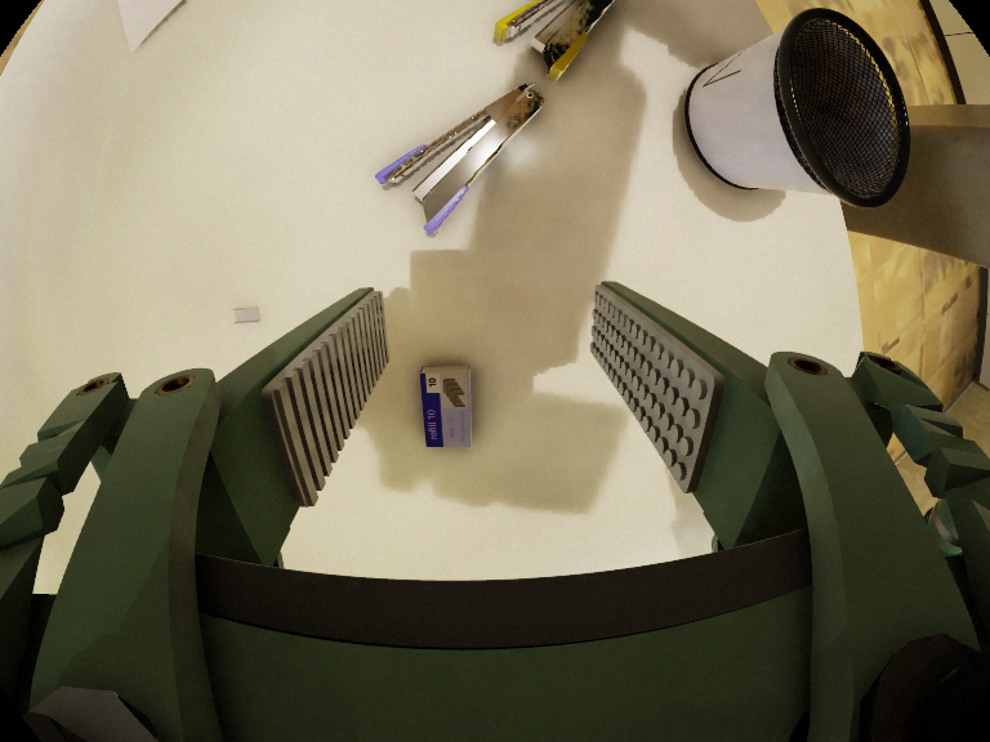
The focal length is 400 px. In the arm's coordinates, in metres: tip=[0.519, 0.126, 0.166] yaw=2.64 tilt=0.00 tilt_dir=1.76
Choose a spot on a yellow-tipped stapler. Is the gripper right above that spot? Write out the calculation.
Yellow-tipped stapler: at (565, 38)
Spot straight below the gripper: (485, 267)
Error right in the picture ≈ 0.042 m
Error up in the picture ≈ 0.126 m
Picture right, in the arm's axes = (cos(yaw), sin(yaw)) = (cos(2.64), sin(2.64)) = (-0.877, 0.481)
Picture up, in the arm's axes = (-sin(yaw), cos(yaw)) = (-0.481, -0.877)
Move = error right × picture right + error up × picture up = 0.042 × (-0.877, 0.481) + 0.126 × (-0.481, -0.877) = (-0.097, -0.090) m
New position = tip + move = (0.519, 0.126) + (-0.097, -0.090) = (0.422, 0.036) m
Distance to move = √((-0.097)² + (-0.090)²) = 0.132 m
Lined up (within 0.02 m)? 0.132 ≥ 0.02, so no
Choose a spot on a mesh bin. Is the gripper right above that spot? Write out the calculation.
Mesh bin: at (789, 114)
Spot straight below the gripper: (485, 267)
Error right in the picture ≈ 0.113 m
Error up in the picture ≈ 0.079 m
Picture right, in the arm's axes = (cos(yaw), sin(yaw)) = (cos(2.64), sin(2.64)) = (-0.877, 0.481)
Picture up, in the arm's axes = (-sin(yaw), cos(yaw)) = (-0.481, -0.877)
Move = error right × picture right + error up × picture up = 0.113 × (-0.877, 0.481) + 0.079 × (-0.481, -0.877) = (-0.137, -0.015) m
New position = tip + move = (0.519, 0.126) + (-0.137, -0.015) = (0.382, 0.111) m
Distance to move = √((-0.137)² + (-0.015)²) = 0.138 m
Lined up (within 0.02 m)? 0.138 ≥ 0.02, so no
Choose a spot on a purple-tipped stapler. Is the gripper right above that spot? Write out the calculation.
Purple-tipped stapler: at (459, 178)
Spot straight below the gripper: (485, 267)
Error right in the picture ≈ -0.012 m
Error up in the picture ≈ 0.048 m
Picture right, in the arm's axes = (cos(yaw), sin(yaw)) = (cos(2.64), sin(2.64)) = (-0.877, 0.481)
Picture up, in the arm's axes = (-sin(yaw), cos(yaw)) = (-0.481, -0.877)
Move = error right × picture right + error up × picture up = -0.012 × (-0.877, 0.481) + 0.048 × (-0.481, -0.877) = (-0.013, -0.048) m
New position = tip + move = (0.519, 0.126) + (-0.013, -0.048) = (0.506, 0.078) m
Distance to move = √((-0.013)² + (-0.048)²) = 0.050 m
Lined up (within 0.02 m)? 0.050 ≥ 0.02, so no
